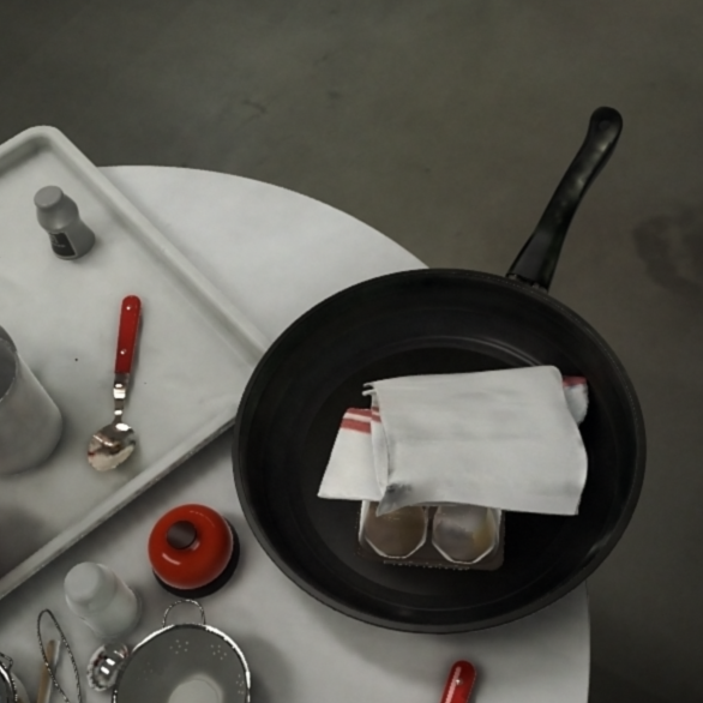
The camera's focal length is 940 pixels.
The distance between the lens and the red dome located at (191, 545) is 70.4 cm.
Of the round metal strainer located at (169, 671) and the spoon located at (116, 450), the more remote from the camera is the spoon.
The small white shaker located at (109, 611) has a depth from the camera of 67.6 cm.
